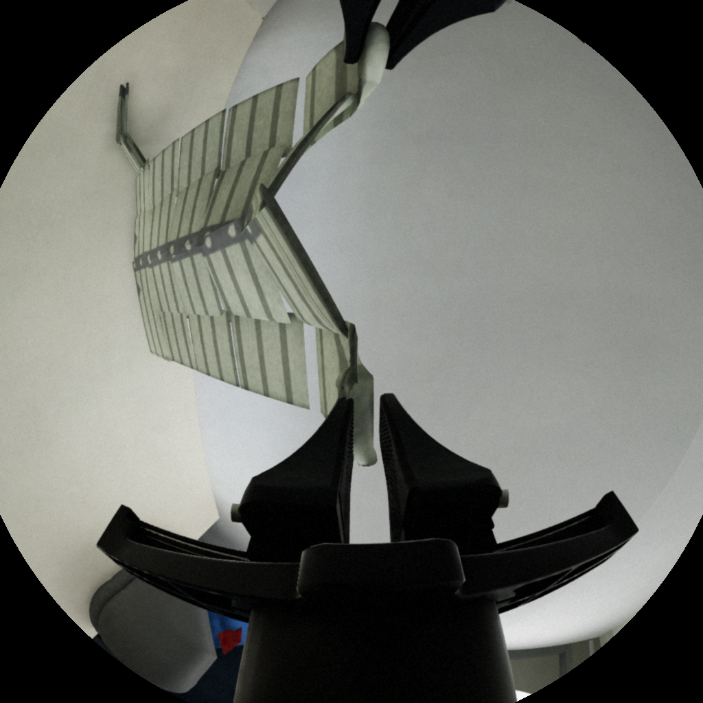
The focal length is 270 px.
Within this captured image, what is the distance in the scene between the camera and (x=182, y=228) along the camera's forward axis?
200mm

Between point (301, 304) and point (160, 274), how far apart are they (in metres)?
0.224

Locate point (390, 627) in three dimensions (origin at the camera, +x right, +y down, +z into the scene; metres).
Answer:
(0.006, 0.040, 0.024)

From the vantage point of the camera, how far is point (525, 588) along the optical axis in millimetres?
38

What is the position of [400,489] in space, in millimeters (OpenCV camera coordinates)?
(13, 36, 63)

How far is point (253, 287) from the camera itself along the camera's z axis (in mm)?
175

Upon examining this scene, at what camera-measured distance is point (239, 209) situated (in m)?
0.157

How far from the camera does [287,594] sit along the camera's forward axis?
1.10 inches

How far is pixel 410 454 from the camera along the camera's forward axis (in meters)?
0.070

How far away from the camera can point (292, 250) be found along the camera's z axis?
4.03 inches

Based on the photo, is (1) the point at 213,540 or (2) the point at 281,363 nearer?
(2) the point at 281,363

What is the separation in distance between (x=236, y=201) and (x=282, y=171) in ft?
0.312

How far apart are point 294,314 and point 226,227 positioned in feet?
0.262

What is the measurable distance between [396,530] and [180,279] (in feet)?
0.897

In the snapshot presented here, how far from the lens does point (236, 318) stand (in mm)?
206

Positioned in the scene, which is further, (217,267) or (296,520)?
(217,267)
